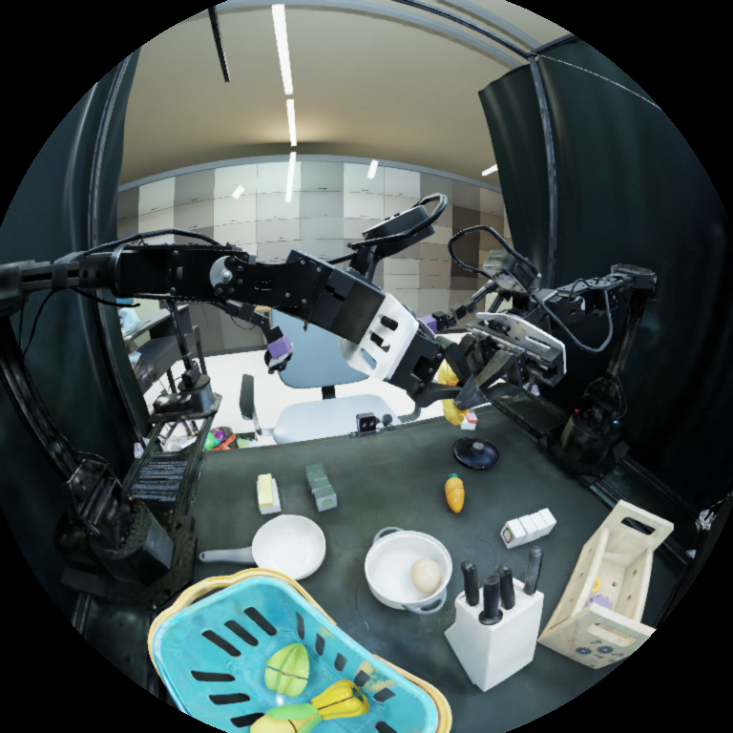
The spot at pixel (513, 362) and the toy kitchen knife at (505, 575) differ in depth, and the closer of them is the toy kitchen knife at (505, 575).
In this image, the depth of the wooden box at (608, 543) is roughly 10 inches.
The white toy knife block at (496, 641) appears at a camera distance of 5 inches.
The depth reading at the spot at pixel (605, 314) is 21 inches.
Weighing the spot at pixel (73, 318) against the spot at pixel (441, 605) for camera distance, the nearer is the spot at pixel (441, 605).
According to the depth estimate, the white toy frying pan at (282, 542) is 14 inches from the camera.
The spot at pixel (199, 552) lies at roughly 12 inches from the camera.
